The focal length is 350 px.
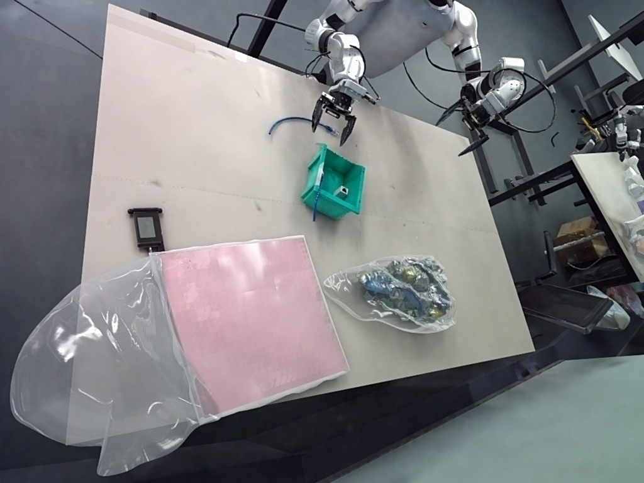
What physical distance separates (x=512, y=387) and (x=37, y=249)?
1807 mm

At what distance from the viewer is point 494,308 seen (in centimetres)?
106.1

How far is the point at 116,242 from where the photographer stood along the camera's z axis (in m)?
0.565

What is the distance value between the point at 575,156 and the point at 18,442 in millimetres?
2741

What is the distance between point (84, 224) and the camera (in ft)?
4.069

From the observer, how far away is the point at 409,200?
3.347 ft

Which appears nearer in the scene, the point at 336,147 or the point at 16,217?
the point at 336,147

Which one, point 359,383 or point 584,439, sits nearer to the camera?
point 359,383

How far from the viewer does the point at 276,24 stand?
2197mm

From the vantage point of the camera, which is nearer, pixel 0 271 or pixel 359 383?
pixel 359 383

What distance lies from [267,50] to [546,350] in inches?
87.09

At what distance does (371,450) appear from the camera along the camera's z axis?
1.003 m

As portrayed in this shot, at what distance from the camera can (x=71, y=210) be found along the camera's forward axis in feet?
4.043

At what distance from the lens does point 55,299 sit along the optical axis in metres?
1.122

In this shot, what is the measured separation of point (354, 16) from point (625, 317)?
1999 mm

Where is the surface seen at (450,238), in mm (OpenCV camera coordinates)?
(394, -11, 1066)

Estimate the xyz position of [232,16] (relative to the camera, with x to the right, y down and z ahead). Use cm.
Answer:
(-51.8, -130.0, 201.0)
